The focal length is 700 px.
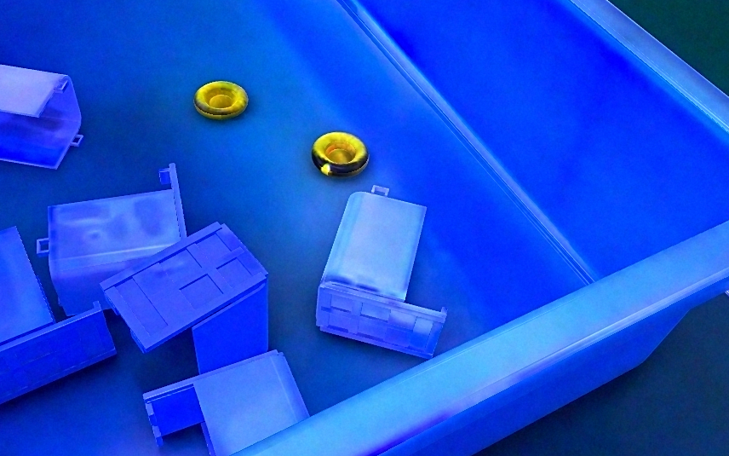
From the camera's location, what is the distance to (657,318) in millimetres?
147

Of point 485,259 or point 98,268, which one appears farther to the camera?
point 485,259

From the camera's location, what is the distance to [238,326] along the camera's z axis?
0.636 ft

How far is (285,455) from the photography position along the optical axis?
0.118 metres

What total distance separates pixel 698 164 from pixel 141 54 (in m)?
0.226

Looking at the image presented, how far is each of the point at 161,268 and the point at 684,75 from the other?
15.2 cm

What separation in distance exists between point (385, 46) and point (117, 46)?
0.120m

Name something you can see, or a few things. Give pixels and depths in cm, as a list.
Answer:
- plastic housing (195, 266): 19.0 cm

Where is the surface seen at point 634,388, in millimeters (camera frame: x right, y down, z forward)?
(87, 51, 228)

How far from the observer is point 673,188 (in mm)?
204

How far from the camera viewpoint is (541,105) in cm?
24.2

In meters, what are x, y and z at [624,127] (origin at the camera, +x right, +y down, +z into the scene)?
(0.078, -0.030, 0.212)

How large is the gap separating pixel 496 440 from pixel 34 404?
0.134 metres

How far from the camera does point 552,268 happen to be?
0.825ft

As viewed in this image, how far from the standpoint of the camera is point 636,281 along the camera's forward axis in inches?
5.85

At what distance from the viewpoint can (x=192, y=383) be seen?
182 millimetres

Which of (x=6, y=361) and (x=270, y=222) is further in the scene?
(x=270, y=222)
